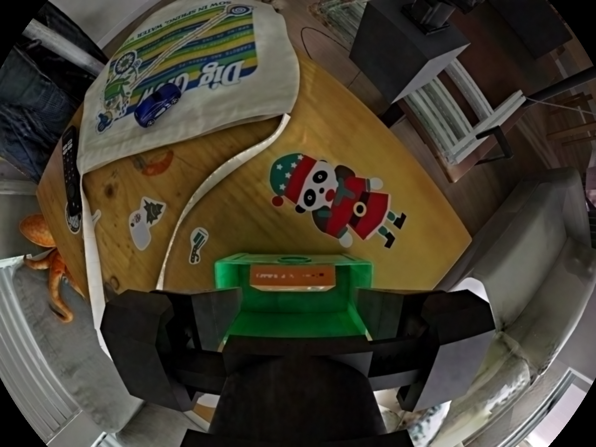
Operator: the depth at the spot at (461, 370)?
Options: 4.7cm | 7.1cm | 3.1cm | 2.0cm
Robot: 7.1cm
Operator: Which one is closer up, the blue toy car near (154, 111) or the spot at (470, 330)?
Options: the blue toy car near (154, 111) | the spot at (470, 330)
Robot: the spot at (470, 330)
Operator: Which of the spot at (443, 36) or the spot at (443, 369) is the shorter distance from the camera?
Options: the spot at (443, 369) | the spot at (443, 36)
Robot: the spot at (443, 369)
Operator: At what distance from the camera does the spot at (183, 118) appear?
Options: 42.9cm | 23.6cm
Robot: 23.6cm
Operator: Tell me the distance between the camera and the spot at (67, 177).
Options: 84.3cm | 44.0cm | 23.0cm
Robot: 23.0cm
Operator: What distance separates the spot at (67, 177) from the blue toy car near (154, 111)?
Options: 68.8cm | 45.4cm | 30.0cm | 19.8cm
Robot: 19.8cm
